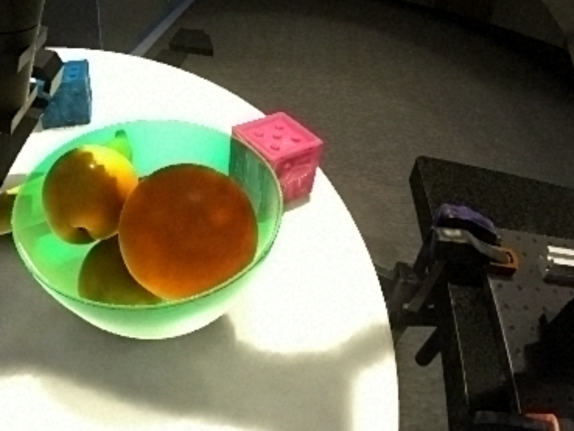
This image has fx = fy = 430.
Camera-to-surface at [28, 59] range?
roughly 198 millimeters

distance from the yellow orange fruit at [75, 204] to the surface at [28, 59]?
roughly 88 millimeters

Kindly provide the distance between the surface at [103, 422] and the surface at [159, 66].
roughly 464 millimeters

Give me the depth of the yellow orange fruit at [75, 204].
roughly 206 millimeters

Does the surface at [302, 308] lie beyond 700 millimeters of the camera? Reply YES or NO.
NO

